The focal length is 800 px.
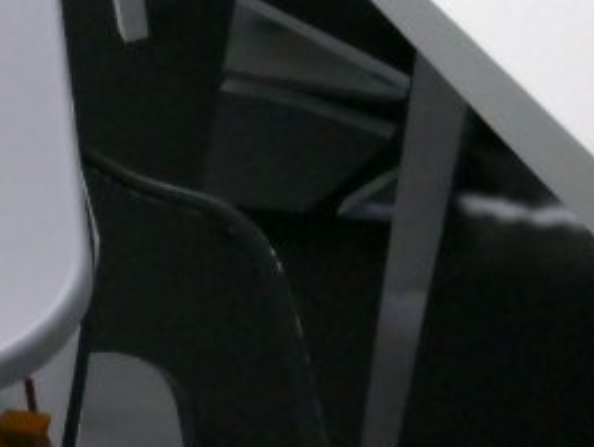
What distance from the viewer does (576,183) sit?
323 millimetres

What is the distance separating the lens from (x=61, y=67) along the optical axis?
0.795ft

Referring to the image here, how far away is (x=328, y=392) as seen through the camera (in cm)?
108.1

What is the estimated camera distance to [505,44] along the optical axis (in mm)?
355

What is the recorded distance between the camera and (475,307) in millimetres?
1175

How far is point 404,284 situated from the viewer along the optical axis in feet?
2.373

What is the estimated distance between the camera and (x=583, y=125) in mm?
320

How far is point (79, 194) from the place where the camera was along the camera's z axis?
8.21 inches
